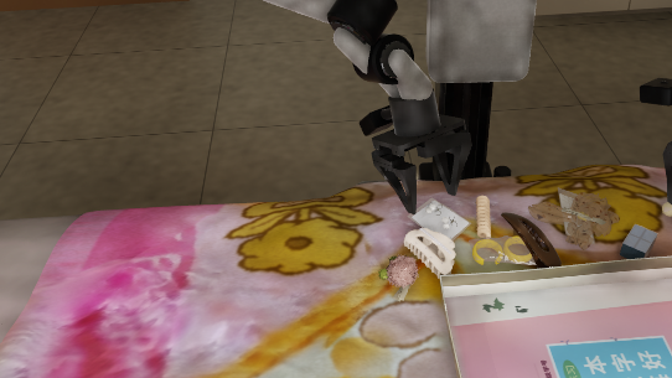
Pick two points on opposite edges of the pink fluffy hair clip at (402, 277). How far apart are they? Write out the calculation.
Physical size ≈ 3.5 cm
Endpoints: (386, 267), (412, 283)
Size in the image = √((412 - 386)² + (283 - 267)²) = 31 px
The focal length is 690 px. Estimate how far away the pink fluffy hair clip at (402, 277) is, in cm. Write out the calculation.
Depth = focal length · physical size / size in the image = 690 · 3.5 / 31 = 77.9 cm
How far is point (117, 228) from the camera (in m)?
0.918
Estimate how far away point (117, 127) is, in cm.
222.8
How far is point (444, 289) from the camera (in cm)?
78.3
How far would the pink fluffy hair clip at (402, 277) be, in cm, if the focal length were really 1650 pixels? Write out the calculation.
Depth = focal length · physical size / size in the image = 1650 · 3.5 / 31 = 186.3 cm
